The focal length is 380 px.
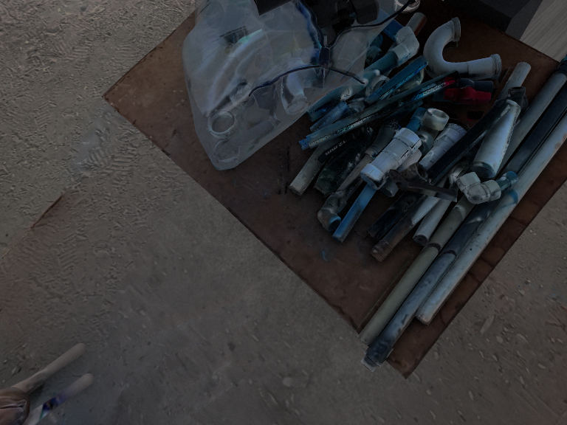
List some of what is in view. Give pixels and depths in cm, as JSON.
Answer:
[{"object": "blue pipe", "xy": [385, 107], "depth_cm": 61.9}, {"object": "long pale greenish pipe", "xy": [456, 212], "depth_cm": 58.4}, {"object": "long dark gray pipe", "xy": [382, 348], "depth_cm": 53.9}, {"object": "long white pipe", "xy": [478, 246], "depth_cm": 56.7}, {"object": "clear bag", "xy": [252, 70], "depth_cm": 55.4}]

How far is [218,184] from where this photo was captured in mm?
686

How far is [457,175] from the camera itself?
0.582 m

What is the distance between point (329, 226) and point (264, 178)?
0.154 m

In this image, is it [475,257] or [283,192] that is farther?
[283,192]

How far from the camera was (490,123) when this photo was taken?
57.0 centimetres

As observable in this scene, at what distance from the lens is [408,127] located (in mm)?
636

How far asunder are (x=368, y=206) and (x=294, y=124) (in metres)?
0.206

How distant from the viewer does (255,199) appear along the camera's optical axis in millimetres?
665

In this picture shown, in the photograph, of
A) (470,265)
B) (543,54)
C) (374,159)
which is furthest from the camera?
(543,54)

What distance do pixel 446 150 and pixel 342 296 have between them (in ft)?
0.930

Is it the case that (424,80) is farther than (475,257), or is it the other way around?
(424,80)

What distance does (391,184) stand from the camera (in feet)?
1.978

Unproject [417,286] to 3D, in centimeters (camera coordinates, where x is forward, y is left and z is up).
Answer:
(56.6, -20.0, -11.1)

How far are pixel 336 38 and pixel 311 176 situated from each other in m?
0.213

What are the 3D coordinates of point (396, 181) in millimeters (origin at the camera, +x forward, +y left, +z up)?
(569, -169, 47)

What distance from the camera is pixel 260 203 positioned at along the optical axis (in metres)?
0.661

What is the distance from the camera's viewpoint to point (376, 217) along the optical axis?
621mm
